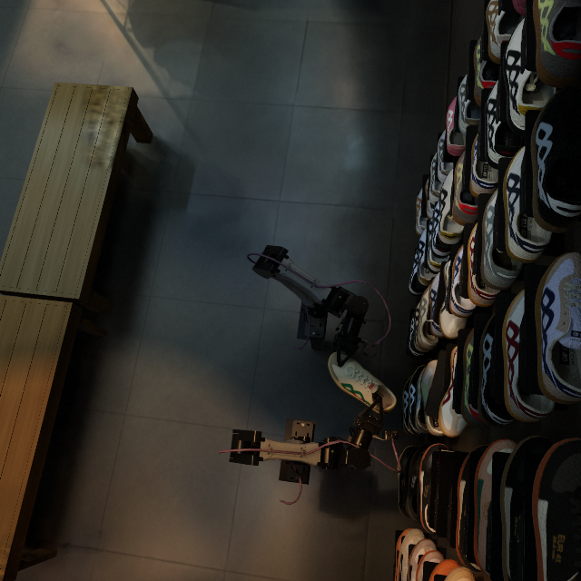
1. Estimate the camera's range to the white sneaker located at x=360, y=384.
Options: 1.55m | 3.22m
1.55m
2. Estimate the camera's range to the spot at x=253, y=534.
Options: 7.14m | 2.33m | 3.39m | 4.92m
2.33m
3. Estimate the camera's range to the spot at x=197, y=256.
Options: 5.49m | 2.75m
2.75m
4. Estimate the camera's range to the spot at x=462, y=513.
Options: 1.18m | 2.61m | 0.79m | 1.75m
1.18m
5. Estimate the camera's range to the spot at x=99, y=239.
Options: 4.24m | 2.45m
2.45m
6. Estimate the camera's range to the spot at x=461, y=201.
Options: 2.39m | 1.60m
1.60m
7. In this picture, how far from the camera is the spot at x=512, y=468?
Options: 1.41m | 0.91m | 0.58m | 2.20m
0.91m
